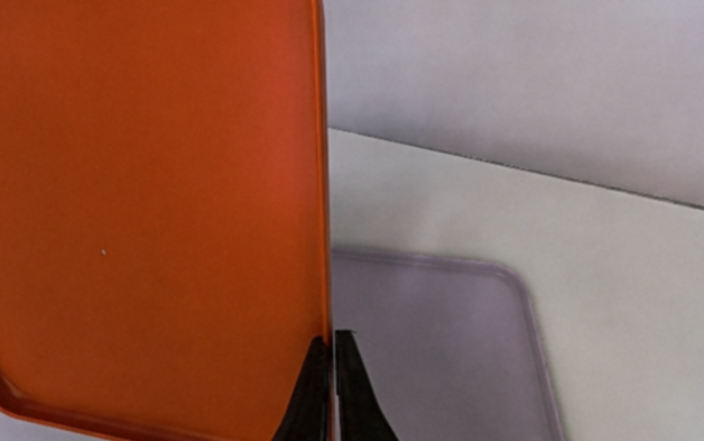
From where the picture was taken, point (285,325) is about 4.0 inches away.
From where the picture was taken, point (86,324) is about 4.8 inches away.
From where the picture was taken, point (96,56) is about 3.3 inches away.
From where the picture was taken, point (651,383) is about 8.8 inches away.
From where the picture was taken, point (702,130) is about 12.2 inches away.
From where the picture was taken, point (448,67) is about 15.2 inches away.
